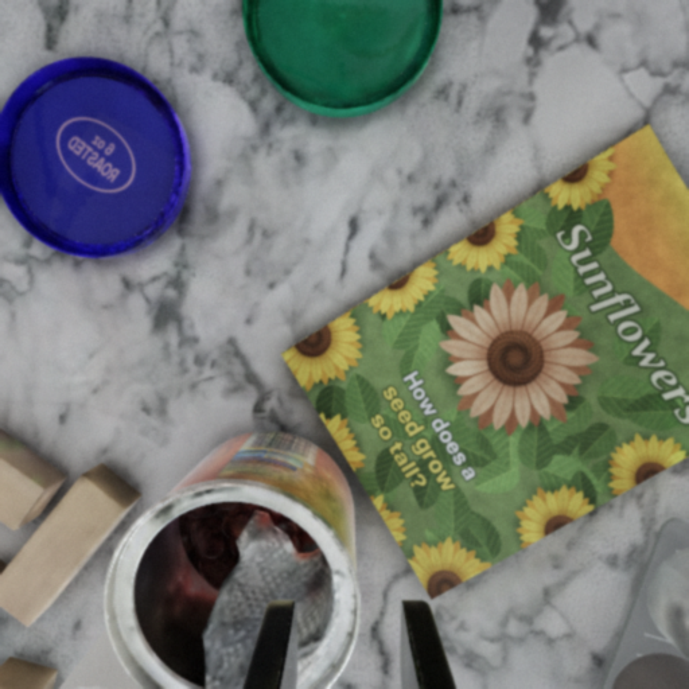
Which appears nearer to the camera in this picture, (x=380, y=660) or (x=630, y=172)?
(x=630, y=172)

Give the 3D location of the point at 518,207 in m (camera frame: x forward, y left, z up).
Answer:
(0.173, -0.077, 0.060)

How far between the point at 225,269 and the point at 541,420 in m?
0.159

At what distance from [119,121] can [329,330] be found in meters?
0.133

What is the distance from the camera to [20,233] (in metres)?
0.185

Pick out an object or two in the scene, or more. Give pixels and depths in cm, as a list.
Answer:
- green magazine [471, 361]: 17.6 cm
- blue lid [76, 162]: 17.8 cm
- wooden block [47, 573]: 18.0 cm

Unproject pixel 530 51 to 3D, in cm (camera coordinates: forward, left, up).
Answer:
(17.7, -8.4, 13.2)

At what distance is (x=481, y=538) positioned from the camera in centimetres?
17.3

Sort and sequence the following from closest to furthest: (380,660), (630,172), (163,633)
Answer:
(163,633) < (630,172) < (380,660)

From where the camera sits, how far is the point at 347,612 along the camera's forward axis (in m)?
0.132

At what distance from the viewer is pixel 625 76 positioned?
0.583 ft

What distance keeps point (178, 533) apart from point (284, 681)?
4.97 inches

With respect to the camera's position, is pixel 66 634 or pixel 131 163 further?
pixel 66 634

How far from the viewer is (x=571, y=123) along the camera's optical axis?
17.9 cm

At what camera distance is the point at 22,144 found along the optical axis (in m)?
0.177

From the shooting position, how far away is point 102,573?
0.645ft

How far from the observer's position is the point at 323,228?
0.184 m

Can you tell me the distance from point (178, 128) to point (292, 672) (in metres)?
0.205
